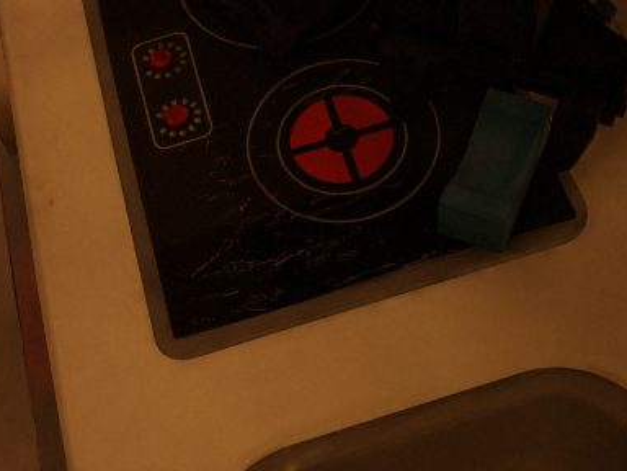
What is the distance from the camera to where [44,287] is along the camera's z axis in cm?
45.4

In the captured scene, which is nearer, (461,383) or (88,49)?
(461,383)

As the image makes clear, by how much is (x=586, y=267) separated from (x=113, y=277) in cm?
20.8

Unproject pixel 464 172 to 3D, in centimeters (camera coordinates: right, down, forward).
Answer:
(6.5, -2.7, 43.3)

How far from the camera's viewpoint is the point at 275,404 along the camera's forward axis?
416 mm

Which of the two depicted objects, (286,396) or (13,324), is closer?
(286,396)

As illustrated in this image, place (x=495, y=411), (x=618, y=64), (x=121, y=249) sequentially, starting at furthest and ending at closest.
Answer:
(x=121, y=249) > (x=495, y=411) > (x=618, y=64)

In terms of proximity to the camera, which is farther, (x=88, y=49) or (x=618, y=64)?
(x=88, y=49)

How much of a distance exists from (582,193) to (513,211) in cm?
4.5

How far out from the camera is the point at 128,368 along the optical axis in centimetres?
43.1

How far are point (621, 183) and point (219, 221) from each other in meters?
0.179

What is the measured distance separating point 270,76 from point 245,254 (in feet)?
0.320

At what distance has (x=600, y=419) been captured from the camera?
404mm

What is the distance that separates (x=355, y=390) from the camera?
0.416 metres

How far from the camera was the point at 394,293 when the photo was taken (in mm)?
432

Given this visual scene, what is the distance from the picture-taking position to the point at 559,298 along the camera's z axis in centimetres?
42.6

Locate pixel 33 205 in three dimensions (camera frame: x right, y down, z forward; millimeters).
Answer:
(-133, -14, 475)

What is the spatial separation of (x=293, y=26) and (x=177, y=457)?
21.1 cm

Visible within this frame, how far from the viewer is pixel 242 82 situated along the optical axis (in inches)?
19.34

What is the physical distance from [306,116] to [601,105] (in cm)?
16.0

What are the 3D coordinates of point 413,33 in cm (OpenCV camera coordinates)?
(3.8, -7.6, 38.0)

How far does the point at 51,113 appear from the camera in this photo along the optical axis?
50.0 cm

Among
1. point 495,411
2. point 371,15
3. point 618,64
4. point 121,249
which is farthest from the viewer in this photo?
point 371,15
